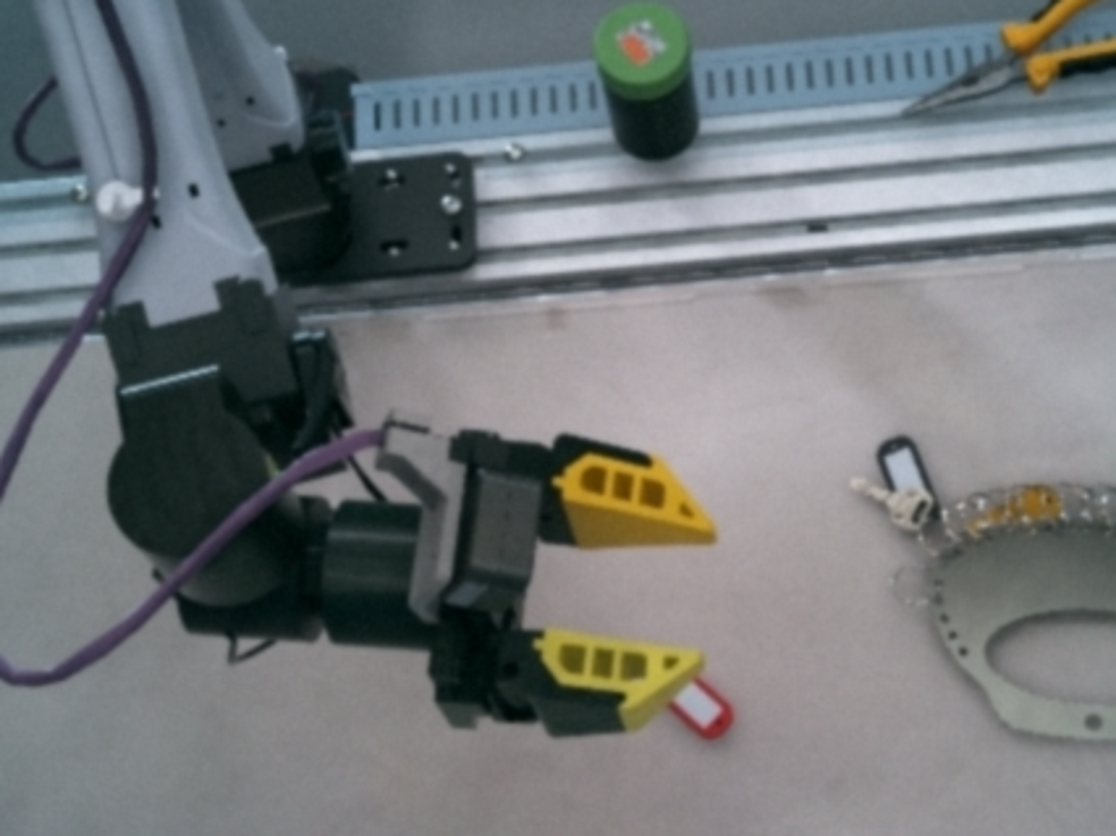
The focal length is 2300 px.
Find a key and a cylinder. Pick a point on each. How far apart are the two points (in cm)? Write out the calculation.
Key: pixel (905, 473), depth ≈ 119.9 cm
Cylinder: pixel (643, 114), depth ≈ 123.1 cm
Offset in the image plane ≈ 23.6 cm
Depth offset = 123.1 - 119.9 = 3.2 cm
Distance = √(offset in the image plane² + depth offset²) = √(23.6² + 3.2²) = 23.8 cm
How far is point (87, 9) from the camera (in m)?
0.866
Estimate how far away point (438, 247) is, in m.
1.262
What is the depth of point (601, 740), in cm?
116.5
